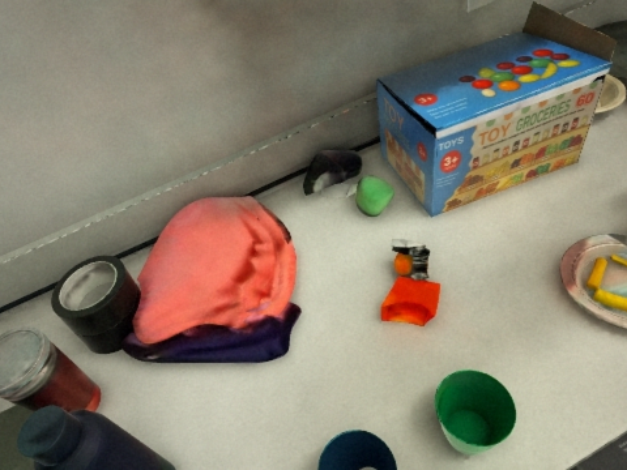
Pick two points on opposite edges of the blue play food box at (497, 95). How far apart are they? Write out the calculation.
Physical span ≈ 24.8 cm
Endpoints: (474, 47), (538, 177)
Apparent span = √((538 - 474)² + (177 - 47)²) = 145 px
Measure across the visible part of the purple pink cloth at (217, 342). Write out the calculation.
Physical span ≈ 23.5 cm
Endpoints: (134, 358), (291, 329)
Apparent span = √((291 - 134)² + (358 - 329)²) = 160 px
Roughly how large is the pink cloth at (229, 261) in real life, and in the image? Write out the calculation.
Physical span ≈ 26.2 cm
Endpoints: (137, 278), (295, 250)
Apparent span = √((295 - 137)² + (278 - 250)²) = 160 px
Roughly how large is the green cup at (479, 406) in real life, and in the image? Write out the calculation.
Physical span ≈ 8.2 cm
Endpoints: (441, 425), (509, 392)
Apparent span = √((509 - 441)² + (425 - 392)²) = 76 px
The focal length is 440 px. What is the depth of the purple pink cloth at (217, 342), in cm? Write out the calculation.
Distance from the camera = focal length · physical span / apparent span = 440 · 23.5 / 160 = 64.6 cm
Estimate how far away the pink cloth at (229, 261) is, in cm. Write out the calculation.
Distance from the camera = focal length · physical span / apparent span = 440 · 26.2 / 160 = 72.0 cm
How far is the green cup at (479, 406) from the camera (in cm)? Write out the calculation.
Distance from the camera = focal length · physical span / apparent span = 440 · 8.2 / 76 = 47.5 cm
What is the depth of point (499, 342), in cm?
58.0
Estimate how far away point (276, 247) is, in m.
0.748
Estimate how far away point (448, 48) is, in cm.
85.8
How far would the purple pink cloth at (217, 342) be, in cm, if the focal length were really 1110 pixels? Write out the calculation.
Distance from the camera = focal length · physical span / apparent span = 1110 · 23.5 / 160 = 163.0 cm
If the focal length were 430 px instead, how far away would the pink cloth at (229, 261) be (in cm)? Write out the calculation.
Distance from the camera = focal length · physical span / apparent span = 430 · 26.2 / 160 = 70.4 cm
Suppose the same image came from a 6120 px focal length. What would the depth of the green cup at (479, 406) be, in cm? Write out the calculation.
Distance from the camera = focal length · physical span / apparent span = 6120 · 8.2 / 76 = 660.3 cm
